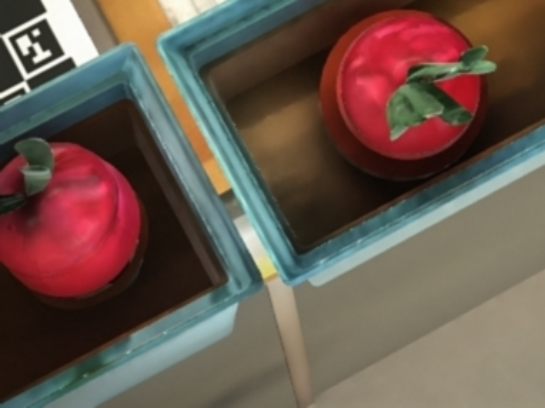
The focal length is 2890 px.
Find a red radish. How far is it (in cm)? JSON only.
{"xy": [54, 213], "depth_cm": 95.8}
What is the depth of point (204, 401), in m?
1.457
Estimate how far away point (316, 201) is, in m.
1.038
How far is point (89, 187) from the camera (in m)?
0.965
